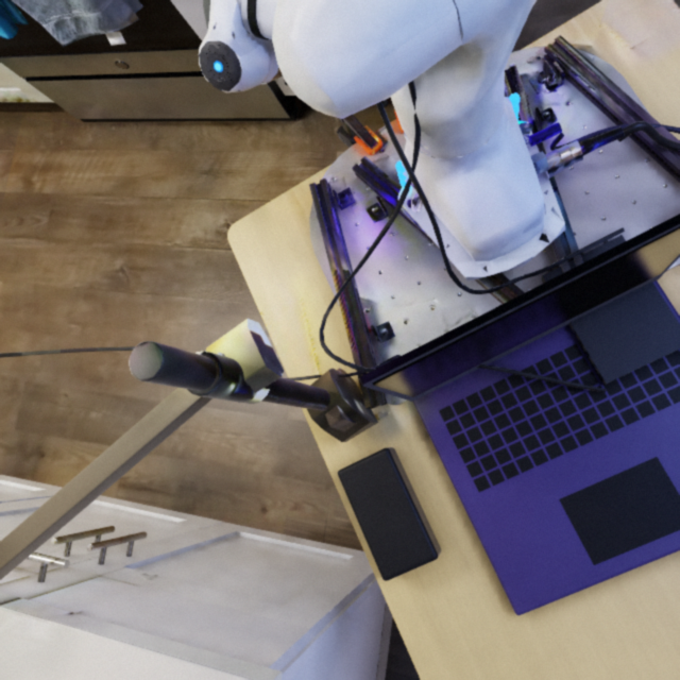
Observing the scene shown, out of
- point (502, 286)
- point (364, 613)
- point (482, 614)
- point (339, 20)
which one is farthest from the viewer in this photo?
point (364, 613)

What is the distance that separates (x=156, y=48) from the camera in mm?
1488

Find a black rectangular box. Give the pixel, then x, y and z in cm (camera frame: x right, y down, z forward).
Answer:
(412,541), at (8.8, 24.3, 72.7)

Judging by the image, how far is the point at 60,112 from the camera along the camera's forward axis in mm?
2022

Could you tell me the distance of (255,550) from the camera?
1.284m

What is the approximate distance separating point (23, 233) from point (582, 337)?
1865 millimetres

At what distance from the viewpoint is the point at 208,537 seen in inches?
51.39

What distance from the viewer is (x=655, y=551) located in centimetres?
67.6

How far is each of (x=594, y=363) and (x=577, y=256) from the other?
132 millimetres

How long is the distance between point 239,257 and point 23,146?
5.078 feet

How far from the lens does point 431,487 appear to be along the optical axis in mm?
778

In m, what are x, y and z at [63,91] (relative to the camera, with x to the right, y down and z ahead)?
(-0.819, -0.734, 1.782)

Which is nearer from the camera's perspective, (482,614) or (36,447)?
(482,614)

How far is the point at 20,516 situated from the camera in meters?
1.284

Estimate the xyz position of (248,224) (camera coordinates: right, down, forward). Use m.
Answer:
(-0.141, -0.176, 0.921)

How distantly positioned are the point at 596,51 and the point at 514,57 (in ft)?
0.348

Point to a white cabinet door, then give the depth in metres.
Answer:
(237, 556), 1.217 metres

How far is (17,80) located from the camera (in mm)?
1773

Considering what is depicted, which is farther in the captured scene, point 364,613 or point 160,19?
point 160,19
